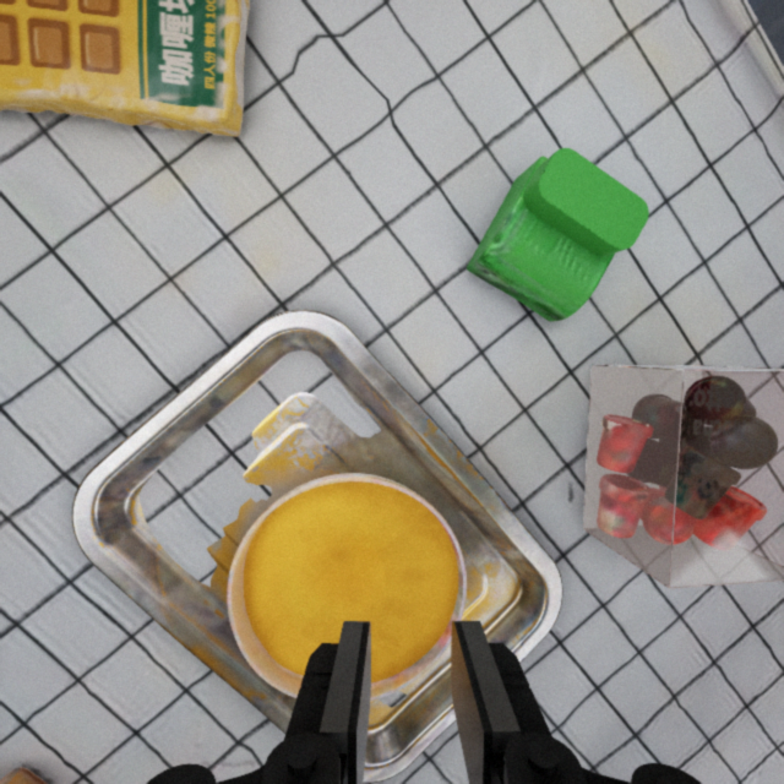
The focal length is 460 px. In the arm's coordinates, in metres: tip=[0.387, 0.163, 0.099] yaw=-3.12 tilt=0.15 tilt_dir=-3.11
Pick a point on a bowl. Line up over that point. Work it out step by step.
Bowl: at (262, 660)
Where the gripper would land: (366, 505)
Offset right in the picture: about -0.052 m
Offset up in the picture: about -0.075 m
Picture right, in the arm's axes = (cos(yaw), sin(yaw)) = (cos(-3.12), sin(-3.12)) = (-1.000, -0.022)
Picture up, in the arm's axes = (-sin(yaw), cos(yaw)) = (0.022, -1.000)
Move = offset right * picture right + offset up * picture up = -0.052 * (-1.000, -0.022) + (-0.075) * (0.022, -1.000) = (0.050, 0.076) m
New position = tip + move = (0.387, 0.163) + (0.050, 0.076) = (0.437, 0.239) m
Length of the move = sqrt(0.050^2 + 0.076^2) = 0.091 m
Lined up before moving (within 0.02 m)? 0.091 >= 0.02, so no
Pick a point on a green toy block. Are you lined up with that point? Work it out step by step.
Green toy block: at (587, 223)
Where the gripper would land: (366, 505)
Offset right in the picture: about 0.110 m
Offset up in the picture: about 0.141 m
Picture right, in the arm's axes = (cos(yaw), sin(yaw)) = (cos(-3.12), sin(-3.12)) = (-1.000, -0.022)
Picture up, in the arm's axes = (-sin(yaw), cos(yaw)) = (0.022, -1.000)
Move = offset right * picture right + offset up * picture up = 0.110 * (-1.000, -0.022) + 0.141 * (0.022, -1.000) = (-0.107, -0.143) m
New position = tip + move = (0.387, 0.163) + (-0.107, -0.143) = (0.280, 0.020) m
Length of the move = sqrt((-0.107)^2 + (-0.143)^2) = 0.179 m
Lined up (within 0.02 m)? 0.179 >= 0.02, so no
